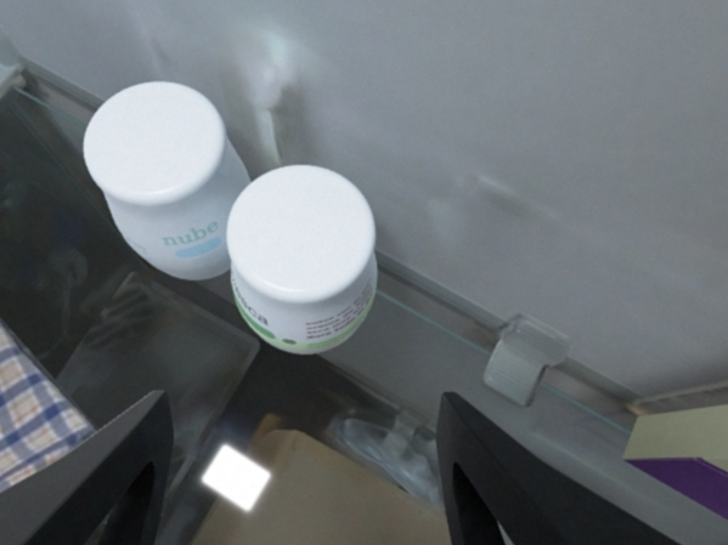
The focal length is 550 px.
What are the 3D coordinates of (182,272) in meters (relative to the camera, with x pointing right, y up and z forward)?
(-0.073, 0.000, 0.215)

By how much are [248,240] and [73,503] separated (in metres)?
0.100

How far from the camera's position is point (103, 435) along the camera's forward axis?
0.090 m

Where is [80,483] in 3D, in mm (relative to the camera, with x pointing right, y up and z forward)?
(-40, -30, 74)

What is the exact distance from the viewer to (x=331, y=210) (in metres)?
0.169

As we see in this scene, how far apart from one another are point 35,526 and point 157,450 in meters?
0.044

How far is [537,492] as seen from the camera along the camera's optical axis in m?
0.078

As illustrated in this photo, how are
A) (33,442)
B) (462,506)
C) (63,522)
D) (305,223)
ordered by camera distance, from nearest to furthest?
(63,522), (462,506), (305,223), (33,442)

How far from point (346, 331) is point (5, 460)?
143mm

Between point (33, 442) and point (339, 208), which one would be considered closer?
point (339, 208)

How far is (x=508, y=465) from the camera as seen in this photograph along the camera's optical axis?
0.085m

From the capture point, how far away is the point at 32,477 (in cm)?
7.5

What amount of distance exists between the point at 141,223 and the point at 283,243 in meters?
0.055

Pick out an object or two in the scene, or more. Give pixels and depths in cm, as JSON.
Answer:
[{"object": "white roll-on bottle", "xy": [299, 276], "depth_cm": 16.0}]

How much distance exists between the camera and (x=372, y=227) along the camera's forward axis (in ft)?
0.552

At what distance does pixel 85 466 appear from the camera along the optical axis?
0.258 feet

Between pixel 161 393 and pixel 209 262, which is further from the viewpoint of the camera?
pixel 209 262

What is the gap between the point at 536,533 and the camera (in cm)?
7.4
